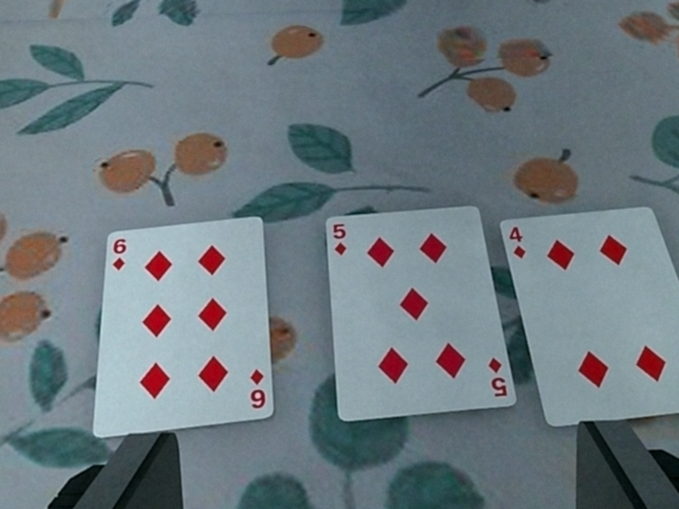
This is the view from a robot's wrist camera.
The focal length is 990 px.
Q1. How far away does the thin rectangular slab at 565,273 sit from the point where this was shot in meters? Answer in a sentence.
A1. The camera sees the thin rectangular slab at 565,273 at a depth of 0.343 m.

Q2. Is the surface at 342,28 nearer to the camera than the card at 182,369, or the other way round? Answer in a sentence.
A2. The nearer to the camera, of the card at 182,369 and the surface at 342,28, is the card at 182,369.

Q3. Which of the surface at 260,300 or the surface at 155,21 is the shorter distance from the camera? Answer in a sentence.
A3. Between the surface at 260,300 and the surface at 155,21, the one closer to the camera is the surface at 260,300.

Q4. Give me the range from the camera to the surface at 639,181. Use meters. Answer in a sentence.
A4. The distance between the camera and the surface at 639,181 comes out to 0.374 m.

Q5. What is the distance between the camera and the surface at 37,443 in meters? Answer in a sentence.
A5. From the viewpoint of this photo, the surface at 37,443 is 0.316 m away.

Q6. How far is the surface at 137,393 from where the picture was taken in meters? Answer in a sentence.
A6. Looking through the camera, the surface at 137,393 is about 0.323 m away.

